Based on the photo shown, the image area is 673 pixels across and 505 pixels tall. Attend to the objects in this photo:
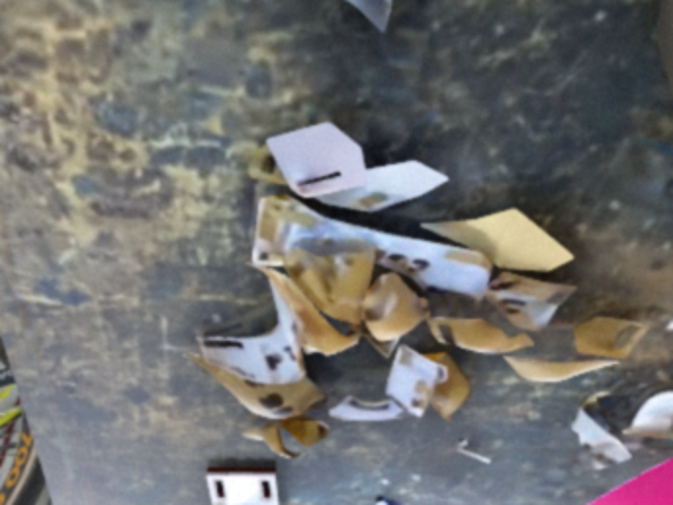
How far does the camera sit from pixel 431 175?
0.294 meters

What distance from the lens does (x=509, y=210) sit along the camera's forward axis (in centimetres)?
30.3

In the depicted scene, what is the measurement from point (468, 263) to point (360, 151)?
2.29 inches

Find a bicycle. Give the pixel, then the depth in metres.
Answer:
(26,472), 1.515 metres

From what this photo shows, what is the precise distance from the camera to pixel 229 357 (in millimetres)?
351

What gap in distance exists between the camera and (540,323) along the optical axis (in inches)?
13.52

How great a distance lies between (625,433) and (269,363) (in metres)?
0.140

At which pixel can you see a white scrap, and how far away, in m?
(351,410), 0.366 m

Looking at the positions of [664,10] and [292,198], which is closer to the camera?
[664,10]

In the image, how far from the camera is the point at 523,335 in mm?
337

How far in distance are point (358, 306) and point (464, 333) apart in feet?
0.121

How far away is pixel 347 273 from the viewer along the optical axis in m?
0.310

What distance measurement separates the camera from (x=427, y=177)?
0.295 metres

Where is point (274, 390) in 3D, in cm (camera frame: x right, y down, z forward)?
(-2.2, 4.9, 35.4)

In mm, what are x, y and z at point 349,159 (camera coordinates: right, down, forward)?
(4, -27, 288)

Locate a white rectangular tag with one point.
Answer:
(247,492)

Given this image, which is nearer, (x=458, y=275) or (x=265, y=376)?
(x=458, y=275)

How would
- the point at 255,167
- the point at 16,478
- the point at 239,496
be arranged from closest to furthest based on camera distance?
the point at 255,167 → the point at 239,496 → the point at 16,478

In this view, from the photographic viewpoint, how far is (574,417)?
0.380 m

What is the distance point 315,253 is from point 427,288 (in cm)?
4.0

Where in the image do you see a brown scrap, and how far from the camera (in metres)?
(331, 276), 0.314 metres
